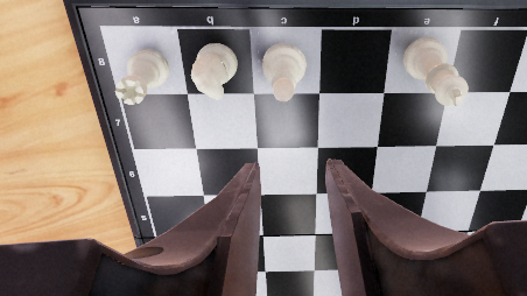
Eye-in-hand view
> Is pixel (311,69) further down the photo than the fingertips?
No.
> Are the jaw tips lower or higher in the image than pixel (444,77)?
Lower.
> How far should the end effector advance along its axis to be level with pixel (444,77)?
Approximately 0.027 m.
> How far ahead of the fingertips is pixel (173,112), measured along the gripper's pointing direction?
Approximately 0.051 m.
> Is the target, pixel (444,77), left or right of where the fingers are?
Right.
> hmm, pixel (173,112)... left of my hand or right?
Left.
